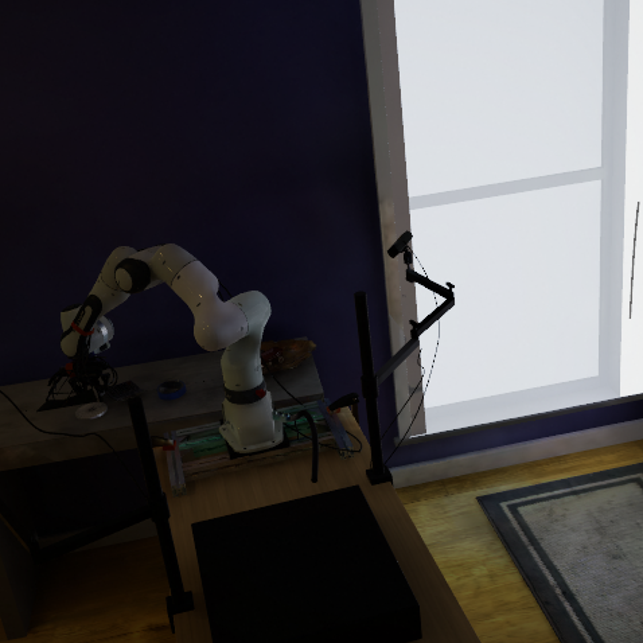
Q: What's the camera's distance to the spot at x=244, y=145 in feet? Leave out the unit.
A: 10.2
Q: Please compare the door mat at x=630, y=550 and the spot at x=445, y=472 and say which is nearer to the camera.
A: door mat at x=630, y=550
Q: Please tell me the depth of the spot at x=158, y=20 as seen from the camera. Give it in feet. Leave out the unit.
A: 9.5
